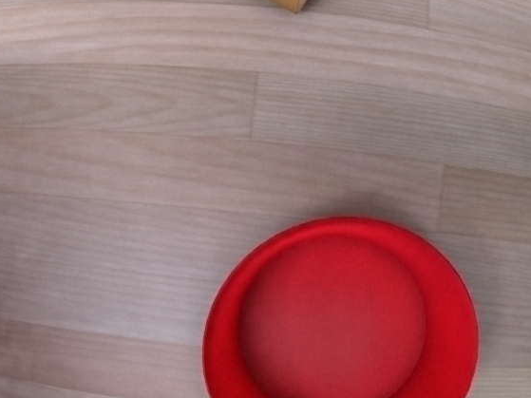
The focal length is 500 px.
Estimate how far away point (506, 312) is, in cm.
25.6
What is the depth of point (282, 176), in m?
0.245
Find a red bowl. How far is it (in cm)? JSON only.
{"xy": [301, 390], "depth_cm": 25.4}
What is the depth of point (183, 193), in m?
0.244
